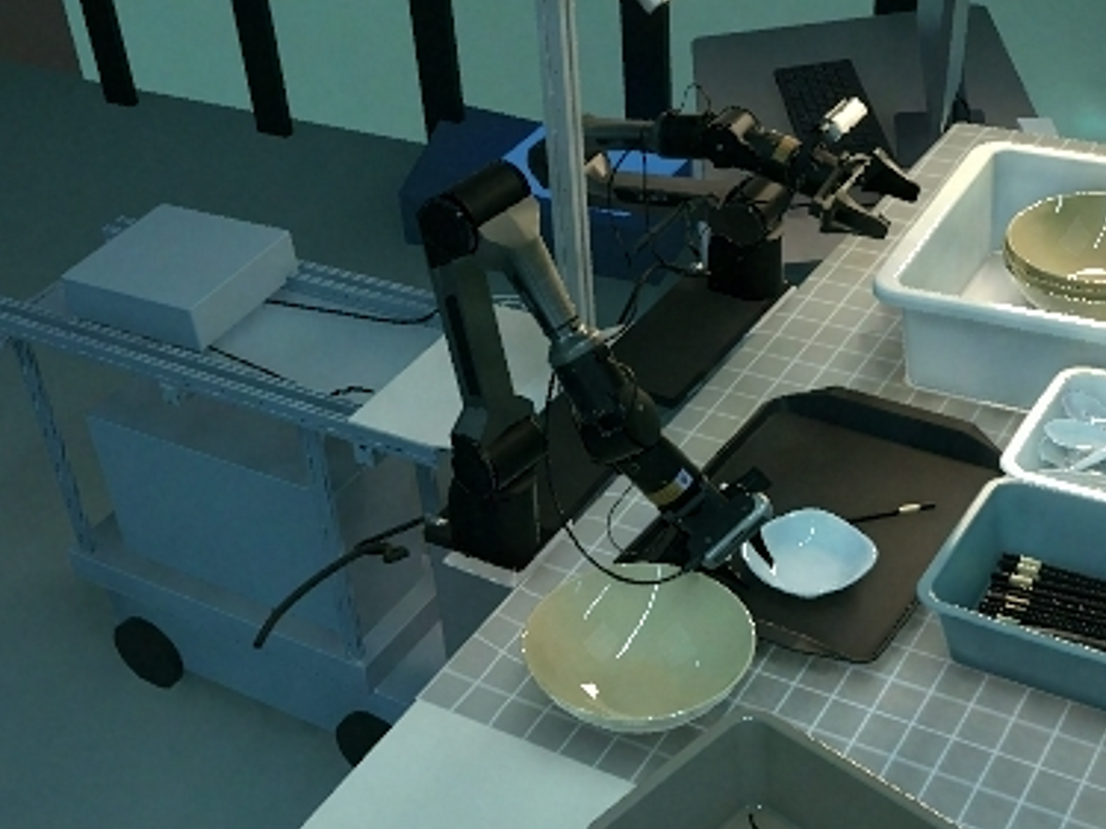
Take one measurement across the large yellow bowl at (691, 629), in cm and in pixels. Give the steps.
True span ≈ 22.0 cm
Edge pixels: (522, 650), (754, 650)
Span in pixels = 754 - 522 = 232 px
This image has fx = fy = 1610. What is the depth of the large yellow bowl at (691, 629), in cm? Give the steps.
Depth = focal length * true span / span in pixels = 1610 * 22.0 / 232 = 152.7 cm
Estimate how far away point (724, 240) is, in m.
2.10
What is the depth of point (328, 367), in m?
2.22
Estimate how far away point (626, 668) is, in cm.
161.7
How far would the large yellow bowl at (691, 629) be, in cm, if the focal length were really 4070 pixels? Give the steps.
Depth = focal length * true span / span in pixels = 4070 * 22.0 / 232 = 385.9 cm
